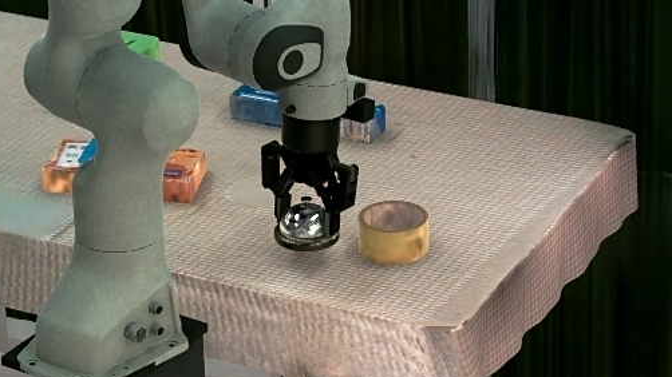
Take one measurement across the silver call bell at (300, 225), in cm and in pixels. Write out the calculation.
True span ≈ 7.0 cm
Opposite edges: (286, 211), (323, 248)
Span in the image = √((323 − 286)² + (248 − 211)²) = 52 px
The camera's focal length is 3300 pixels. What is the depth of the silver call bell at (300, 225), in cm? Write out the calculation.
Distance = focal length × true span / span in the image = 3300 × 7.0 / 52 = 444.2 cm
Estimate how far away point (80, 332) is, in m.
4.018
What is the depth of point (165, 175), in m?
4.446
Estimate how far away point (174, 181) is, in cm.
443.6
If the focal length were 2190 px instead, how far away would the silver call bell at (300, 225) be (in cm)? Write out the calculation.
Distance = focal length × true span / span in the image = 2190 × 7.0 / 52 = 294.8 cm
